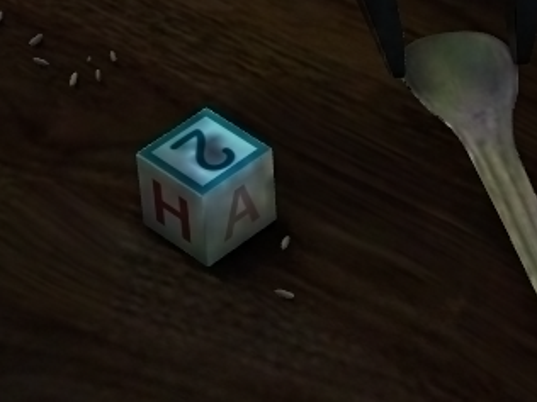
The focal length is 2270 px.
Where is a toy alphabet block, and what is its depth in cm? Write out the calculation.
Location: (180, 173)
Endpoints: (170, 131), (246, 240)
Apparent size = √((246 − 170)² + (240 − 131)²) = 133 px
Real size ≈ 4.1 cm
Depth = focal length × real size ÷ apparent size = 2270 × 4.1 ÷ 133 = 70.0 cm
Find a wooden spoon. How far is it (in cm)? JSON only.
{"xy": [444, 80], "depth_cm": 71.5}
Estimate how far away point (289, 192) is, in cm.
72.8
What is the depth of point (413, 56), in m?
0.722
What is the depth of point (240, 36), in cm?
79.0
